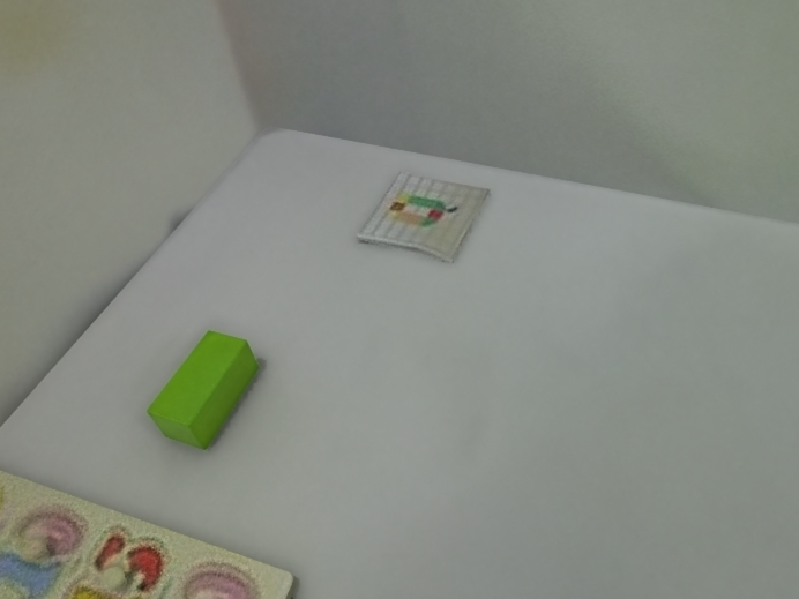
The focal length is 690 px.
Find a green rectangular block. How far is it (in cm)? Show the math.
Position in the image: (211, 382)
Edges: (170, 438), (236, 337)
Span in pixels = sqrt((236 - 170)**2 + (438 - 337)**2) = 121 px
Physical span ~ 6.9 cm
Depth = focal length * physical span / span in pixels = 690 * 6.9 / 121 = 39.3 cm
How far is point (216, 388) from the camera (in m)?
0.404
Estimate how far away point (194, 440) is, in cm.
39.9
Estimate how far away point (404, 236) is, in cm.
52.2
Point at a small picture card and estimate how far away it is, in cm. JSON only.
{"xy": [403, 217], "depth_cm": 53.6}
